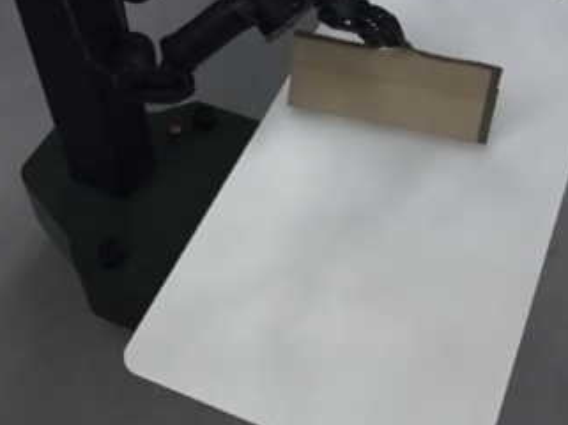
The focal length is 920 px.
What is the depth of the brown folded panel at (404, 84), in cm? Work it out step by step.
Actual size ≈ 39.8 cm
Opposite edges: (292, 62), (495, 102)
Size in pixels = √((495 - 292)² + (102 - 62)²) = 207 px
Depth = focal length × actual size / size in pixels = 920 × 39.8 / 207 = 176.9 cm
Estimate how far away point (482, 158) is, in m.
1.770
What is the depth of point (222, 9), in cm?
158.1
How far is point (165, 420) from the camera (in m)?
2.267
